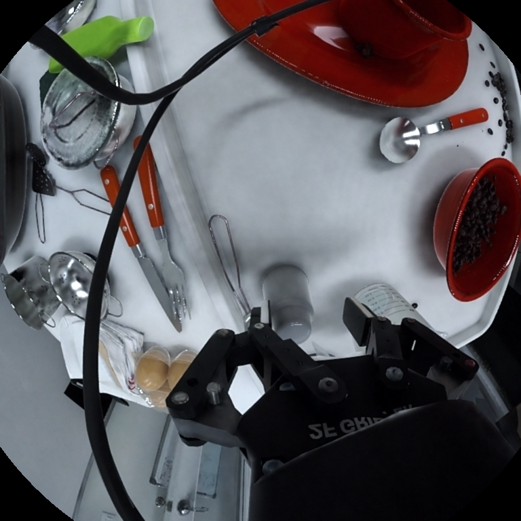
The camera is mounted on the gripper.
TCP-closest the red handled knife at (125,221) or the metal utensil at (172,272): the metal utensil
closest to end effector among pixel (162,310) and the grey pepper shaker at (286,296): the grey pepper shaker at (286,296)
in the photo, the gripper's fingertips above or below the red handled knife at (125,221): below
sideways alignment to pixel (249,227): left by 0.05 m
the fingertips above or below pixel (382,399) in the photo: above
